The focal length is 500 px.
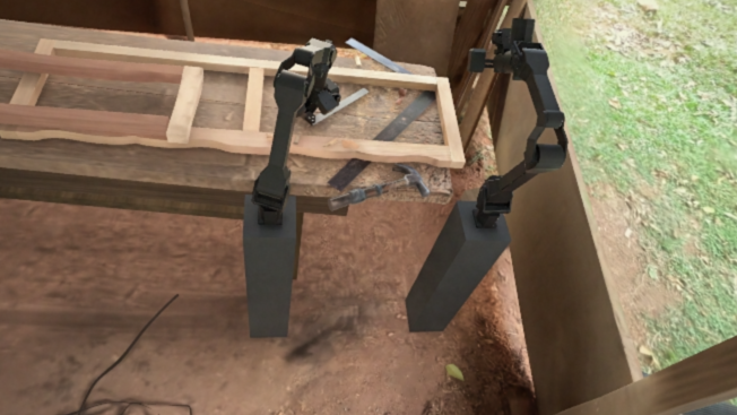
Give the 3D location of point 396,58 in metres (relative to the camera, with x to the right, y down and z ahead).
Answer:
(0.143, -0.772, 2.611)

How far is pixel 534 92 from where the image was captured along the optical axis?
3.858 feet

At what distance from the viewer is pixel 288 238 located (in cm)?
133.4

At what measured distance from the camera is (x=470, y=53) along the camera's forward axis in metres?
1.368

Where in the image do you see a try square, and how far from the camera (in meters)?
[311,119], 1.566 meters

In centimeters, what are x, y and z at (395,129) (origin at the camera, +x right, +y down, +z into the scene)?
(8.6, -25.3, 162.9)

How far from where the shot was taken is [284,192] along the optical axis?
1.273 m

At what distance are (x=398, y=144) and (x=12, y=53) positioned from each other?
1.145m

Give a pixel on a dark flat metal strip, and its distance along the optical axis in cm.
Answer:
[398,128], 163.4 cm

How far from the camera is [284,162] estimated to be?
1242 mm

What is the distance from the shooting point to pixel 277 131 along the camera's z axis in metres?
1.211

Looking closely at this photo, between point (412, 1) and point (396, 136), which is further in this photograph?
point (412, 1)

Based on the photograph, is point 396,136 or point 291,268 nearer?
point 291,268

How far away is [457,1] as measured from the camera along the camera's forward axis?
2397 millimetres

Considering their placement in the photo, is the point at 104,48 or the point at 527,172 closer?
the point at 527,172

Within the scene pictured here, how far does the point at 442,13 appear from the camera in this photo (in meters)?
2.435

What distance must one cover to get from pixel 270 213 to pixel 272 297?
16.94 inches

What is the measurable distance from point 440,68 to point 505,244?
143.2 cm

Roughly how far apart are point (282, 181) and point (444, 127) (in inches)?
24.90
